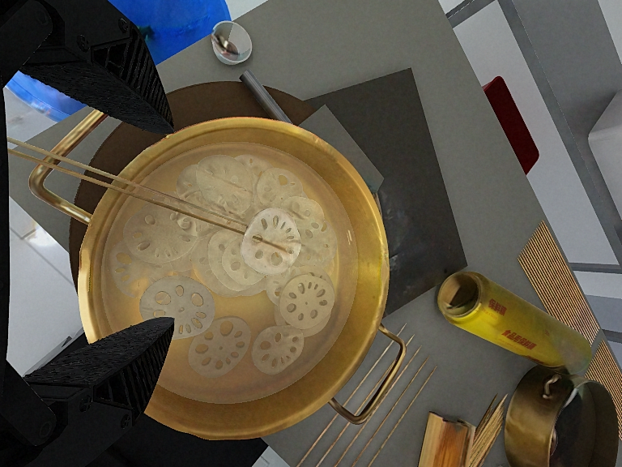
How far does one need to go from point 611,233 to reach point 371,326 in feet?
3.733

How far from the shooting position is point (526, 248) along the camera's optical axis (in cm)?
82.2

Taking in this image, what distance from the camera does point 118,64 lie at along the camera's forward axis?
12.3 cm

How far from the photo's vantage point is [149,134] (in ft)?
1.252

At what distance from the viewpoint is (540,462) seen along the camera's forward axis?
0.699 m

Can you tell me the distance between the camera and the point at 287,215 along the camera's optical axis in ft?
1.299

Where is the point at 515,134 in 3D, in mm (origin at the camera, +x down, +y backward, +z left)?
(-425, -1482, -877)

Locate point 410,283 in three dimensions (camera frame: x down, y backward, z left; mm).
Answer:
(91, -630, -181)

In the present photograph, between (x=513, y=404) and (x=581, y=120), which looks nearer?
(x=513, y=404)

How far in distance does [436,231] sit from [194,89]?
1.595 feet

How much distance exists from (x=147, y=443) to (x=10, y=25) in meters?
1.002

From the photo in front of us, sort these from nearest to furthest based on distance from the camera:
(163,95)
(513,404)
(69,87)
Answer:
1. (69,87)
2. (163,95)
3. (513,404)

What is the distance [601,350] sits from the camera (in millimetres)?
970

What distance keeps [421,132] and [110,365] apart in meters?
0.642

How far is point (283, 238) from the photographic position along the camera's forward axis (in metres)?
0.397

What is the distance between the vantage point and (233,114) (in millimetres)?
425

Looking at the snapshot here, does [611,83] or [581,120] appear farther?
[611,83]
